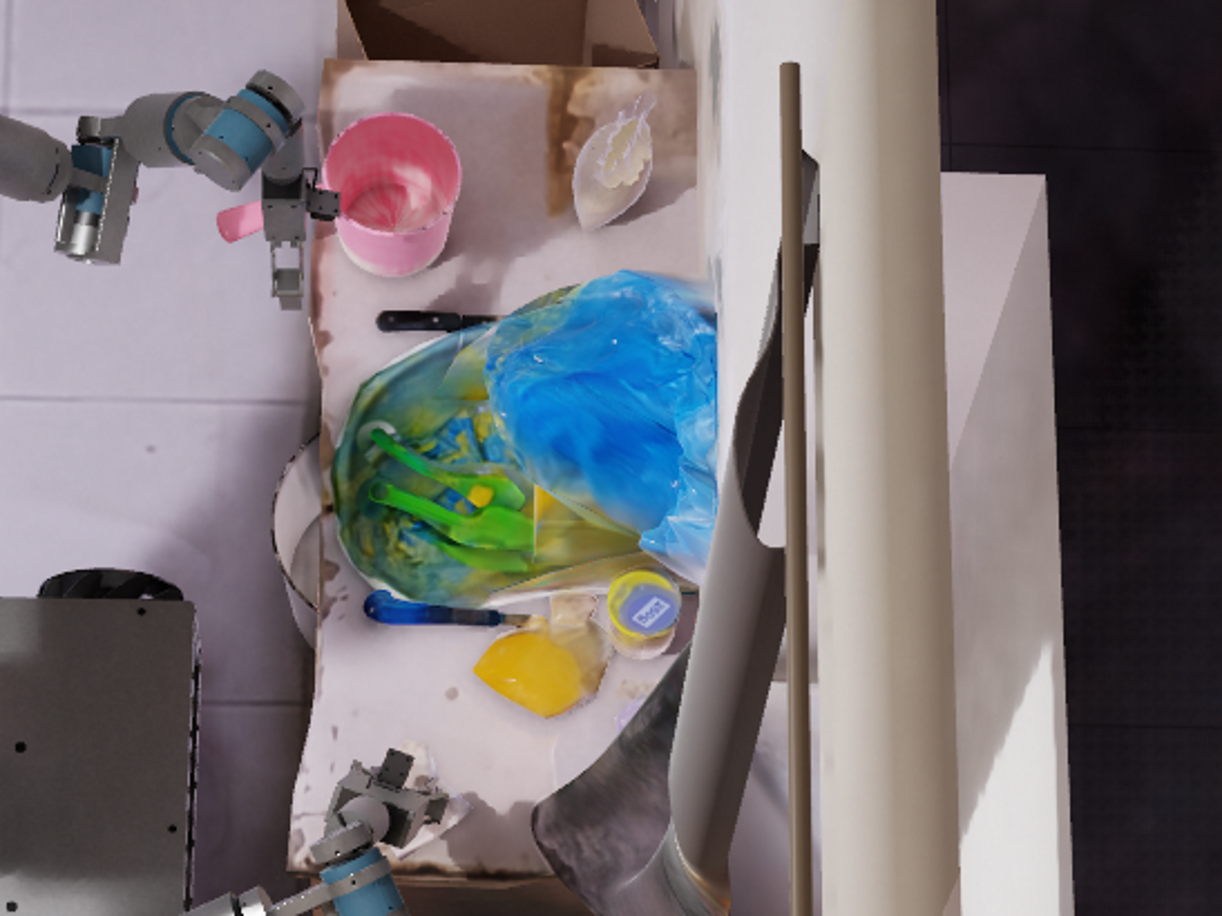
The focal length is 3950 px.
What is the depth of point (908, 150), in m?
2.356
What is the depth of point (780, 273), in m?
2.925
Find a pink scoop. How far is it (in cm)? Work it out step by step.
Location: (403, 155)
Edges: (364, 269), (409, 114)
Size in pixels = √((409 - 364)² + (269 - 114)²) = 161 px
Physical size ≈ 17.5 cm
Depth = focal length · physical size / size in pixels = 3950 · 17.5 / 161 = 429.3 cm
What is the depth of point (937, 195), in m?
2.213
